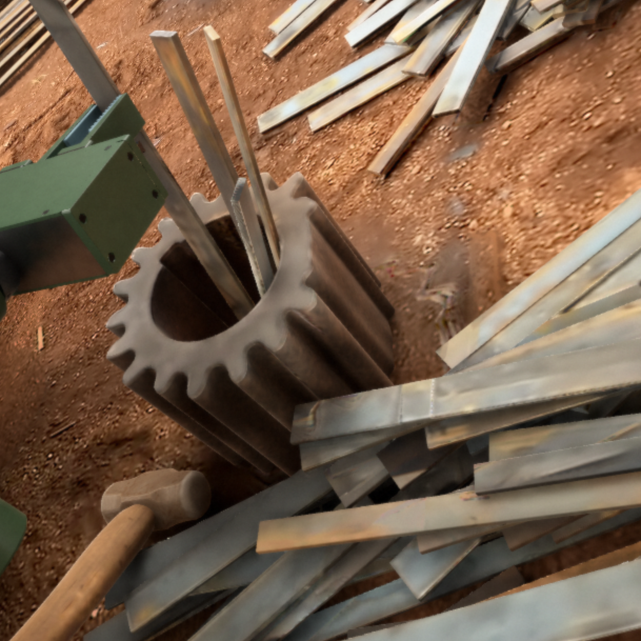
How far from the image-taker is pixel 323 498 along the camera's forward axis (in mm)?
563

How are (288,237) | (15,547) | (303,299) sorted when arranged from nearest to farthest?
(15,547), (303,299), (288,237)

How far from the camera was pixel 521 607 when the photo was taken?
436 millimetres

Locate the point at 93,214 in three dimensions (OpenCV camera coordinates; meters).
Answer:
(-0.115, -0.054, 0.404)

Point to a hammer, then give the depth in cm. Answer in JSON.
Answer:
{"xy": [54, 621], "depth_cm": 52.2}

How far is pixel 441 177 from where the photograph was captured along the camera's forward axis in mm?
733

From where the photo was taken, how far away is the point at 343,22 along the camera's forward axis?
95.8 centimetres

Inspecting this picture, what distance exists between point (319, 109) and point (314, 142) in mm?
48

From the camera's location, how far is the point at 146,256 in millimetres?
628

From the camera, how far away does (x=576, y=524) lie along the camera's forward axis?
1.567 feet

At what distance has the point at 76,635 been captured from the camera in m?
0.651

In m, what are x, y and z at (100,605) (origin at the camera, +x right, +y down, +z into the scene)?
(-0.179, 0.232, 0.655)

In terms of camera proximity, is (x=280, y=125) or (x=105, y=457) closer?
(x=105, y=457)

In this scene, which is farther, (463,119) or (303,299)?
(463,119)

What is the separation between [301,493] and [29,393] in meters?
0.421

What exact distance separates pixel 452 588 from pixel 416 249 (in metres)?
0.302

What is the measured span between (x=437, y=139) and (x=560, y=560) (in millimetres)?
425

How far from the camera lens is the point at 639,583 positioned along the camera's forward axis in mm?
407
